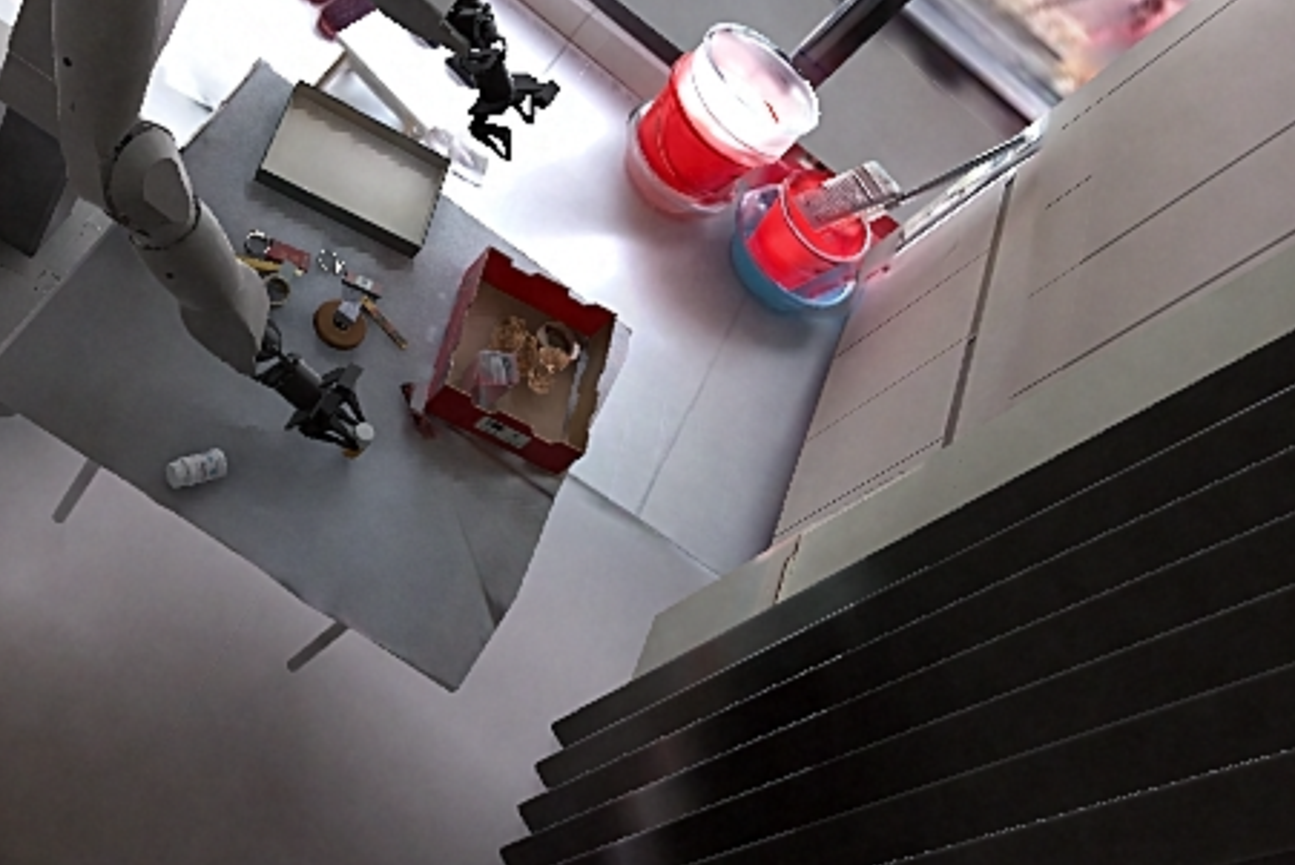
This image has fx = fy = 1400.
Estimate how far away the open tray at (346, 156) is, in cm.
233.1
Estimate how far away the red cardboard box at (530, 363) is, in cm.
232.8
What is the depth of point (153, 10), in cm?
150.2
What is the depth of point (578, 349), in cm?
245.2
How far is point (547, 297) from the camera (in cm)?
243.8
